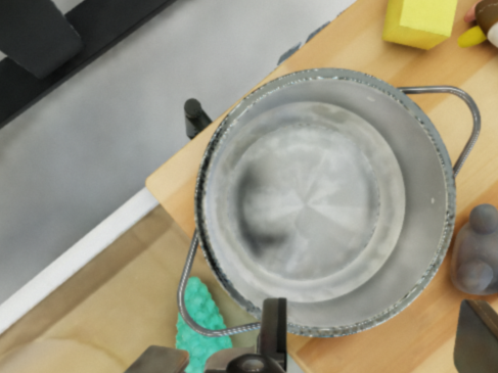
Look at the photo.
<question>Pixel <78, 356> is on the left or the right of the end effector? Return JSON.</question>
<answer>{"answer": "left"}</answer>
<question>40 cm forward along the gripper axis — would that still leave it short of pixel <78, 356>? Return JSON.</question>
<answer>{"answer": false}</answer>
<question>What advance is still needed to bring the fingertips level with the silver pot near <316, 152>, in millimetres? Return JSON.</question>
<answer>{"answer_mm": 176}</answer>
